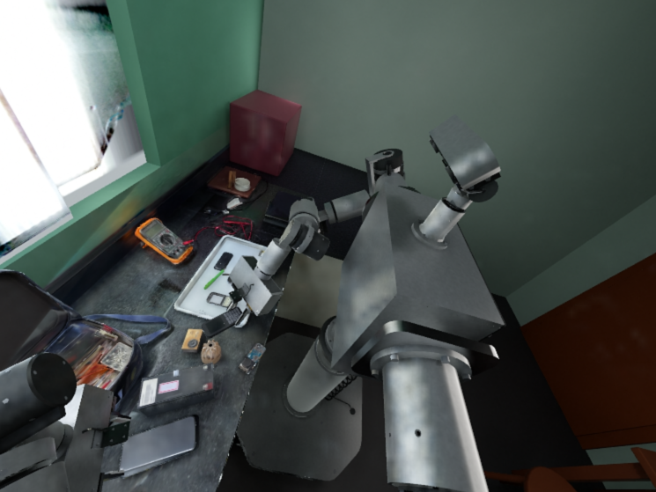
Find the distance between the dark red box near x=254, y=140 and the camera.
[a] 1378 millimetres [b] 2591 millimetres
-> a
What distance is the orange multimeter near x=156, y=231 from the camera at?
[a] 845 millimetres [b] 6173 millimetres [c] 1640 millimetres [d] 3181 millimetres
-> a
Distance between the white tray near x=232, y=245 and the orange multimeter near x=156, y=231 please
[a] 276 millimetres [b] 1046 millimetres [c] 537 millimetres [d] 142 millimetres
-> a
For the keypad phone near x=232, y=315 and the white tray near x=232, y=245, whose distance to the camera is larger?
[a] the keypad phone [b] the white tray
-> b
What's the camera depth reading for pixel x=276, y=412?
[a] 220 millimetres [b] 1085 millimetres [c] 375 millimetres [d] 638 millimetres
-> b
